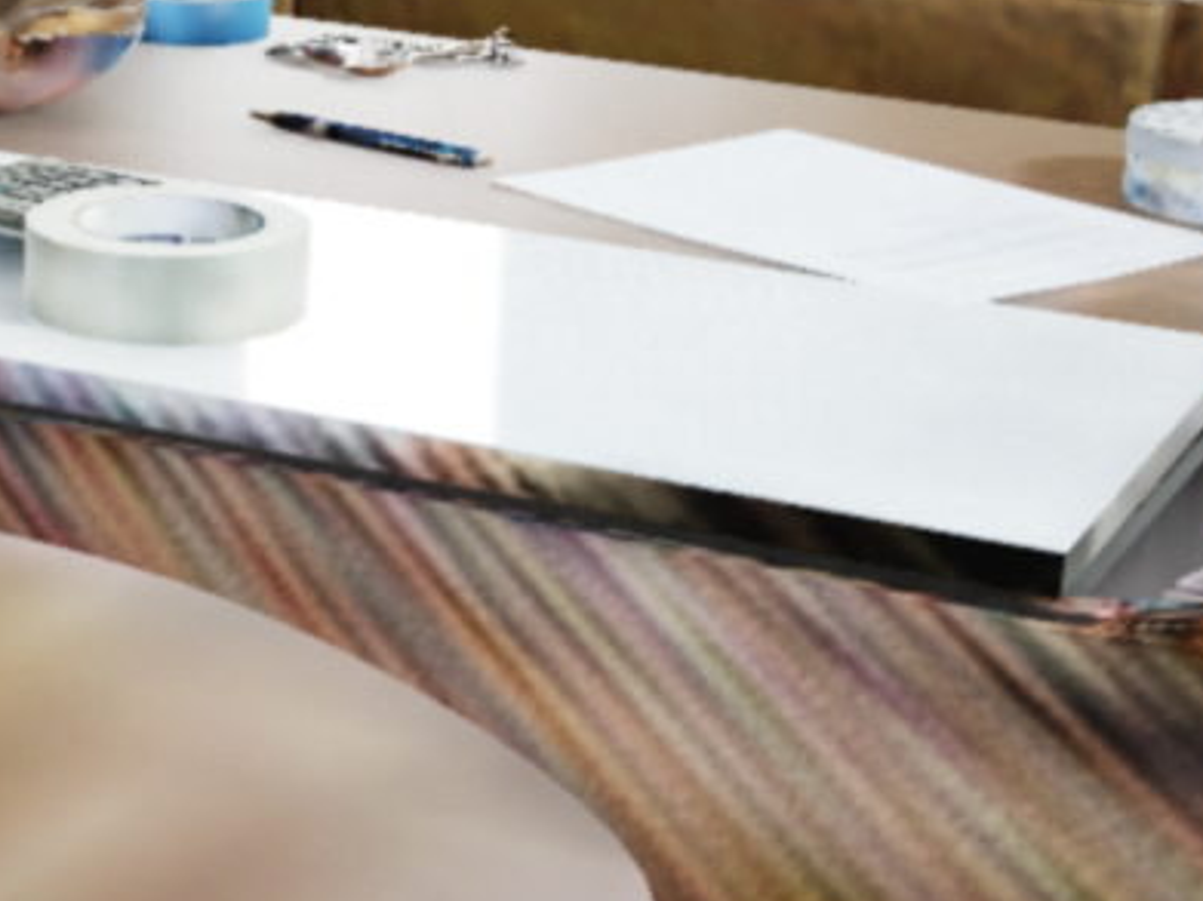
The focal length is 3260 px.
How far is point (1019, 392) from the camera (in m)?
1.263
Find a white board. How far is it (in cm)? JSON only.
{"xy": [543, 373], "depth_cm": 126.8}
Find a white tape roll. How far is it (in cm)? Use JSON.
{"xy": [136, 247], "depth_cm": 128.5}
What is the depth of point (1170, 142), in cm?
153.4
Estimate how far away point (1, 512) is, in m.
1.286
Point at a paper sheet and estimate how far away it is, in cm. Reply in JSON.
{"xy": [866, 219], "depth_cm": 152.5}
